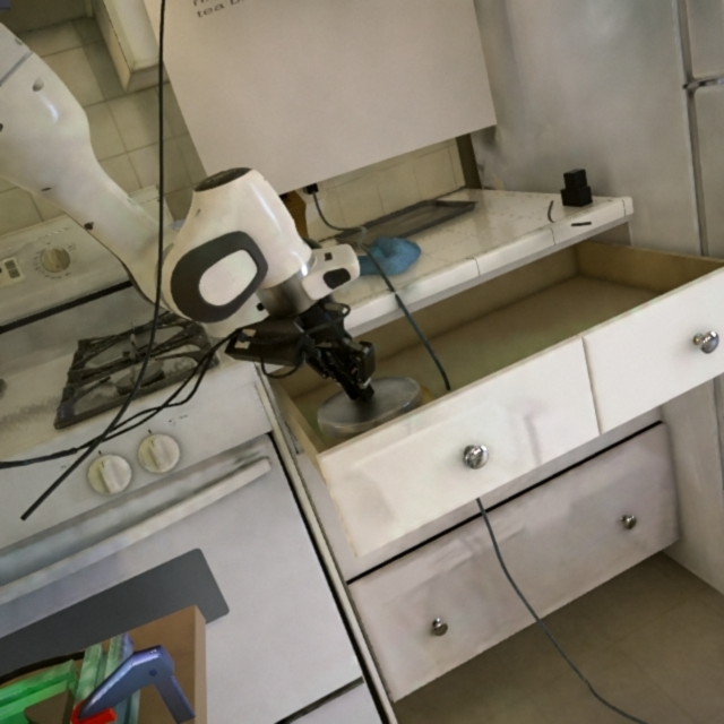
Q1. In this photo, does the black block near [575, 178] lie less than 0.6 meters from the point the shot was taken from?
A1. No.

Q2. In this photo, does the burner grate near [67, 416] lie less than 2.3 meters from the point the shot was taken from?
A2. Yes.

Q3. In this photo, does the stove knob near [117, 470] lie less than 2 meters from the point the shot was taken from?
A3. Yes.

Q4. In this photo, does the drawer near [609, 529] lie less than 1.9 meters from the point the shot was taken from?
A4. Yes.

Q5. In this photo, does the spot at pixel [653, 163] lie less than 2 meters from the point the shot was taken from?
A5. Yes.

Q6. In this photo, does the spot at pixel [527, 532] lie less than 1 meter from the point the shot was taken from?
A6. No.

